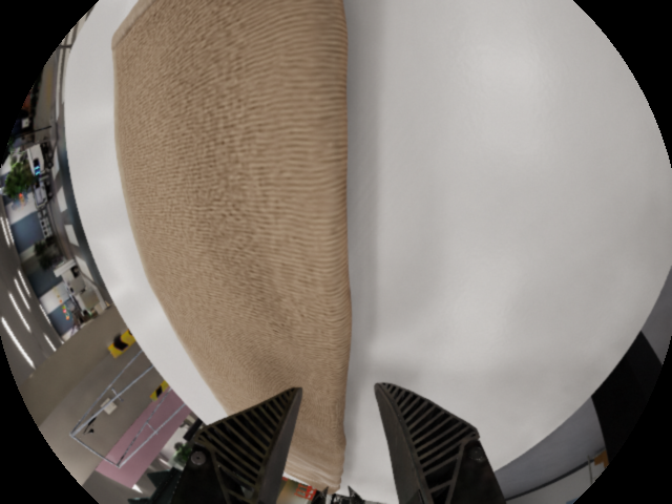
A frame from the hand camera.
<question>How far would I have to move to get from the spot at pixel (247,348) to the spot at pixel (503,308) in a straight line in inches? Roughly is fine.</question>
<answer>The spot at pixel (503,308) lies at a distance from the spot at pixel (247,348) of about 6 inches.</answer>
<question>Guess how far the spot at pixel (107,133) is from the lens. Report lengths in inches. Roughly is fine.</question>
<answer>The camera sees the spot at pixel (107,133) at a depth of 4 inches.</answer>
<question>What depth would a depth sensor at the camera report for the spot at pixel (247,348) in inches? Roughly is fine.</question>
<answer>The estimated depth of the spot at pixel (247,348) from the camera is 5 inches.</answer>
